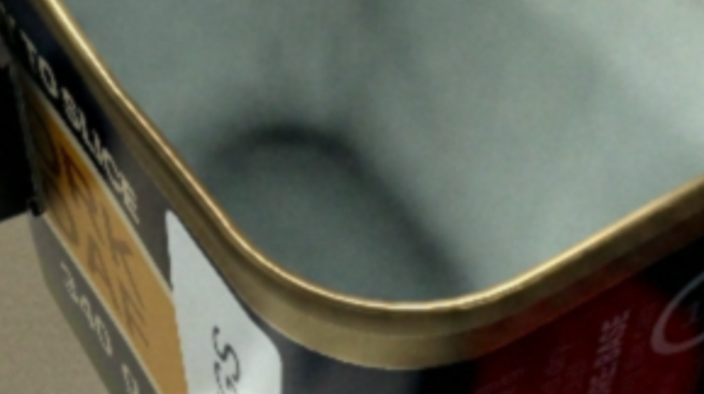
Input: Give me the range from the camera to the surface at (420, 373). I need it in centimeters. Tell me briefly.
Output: 11 centimeters or so.
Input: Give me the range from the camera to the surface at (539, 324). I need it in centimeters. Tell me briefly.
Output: 11 centimeters or so.
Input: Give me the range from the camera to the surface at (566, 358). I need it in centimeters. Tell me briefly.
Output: 12 centimeters or so.
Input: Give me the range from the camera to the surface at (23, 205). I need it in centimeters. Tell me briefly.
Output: 17 centimeters or so.
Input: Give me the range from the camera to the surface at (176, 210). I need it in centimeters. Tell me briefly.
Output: 12 centimeters or so.
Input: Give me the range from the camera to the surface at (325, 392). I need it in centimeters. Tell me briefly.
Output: 11 centimeters or so.
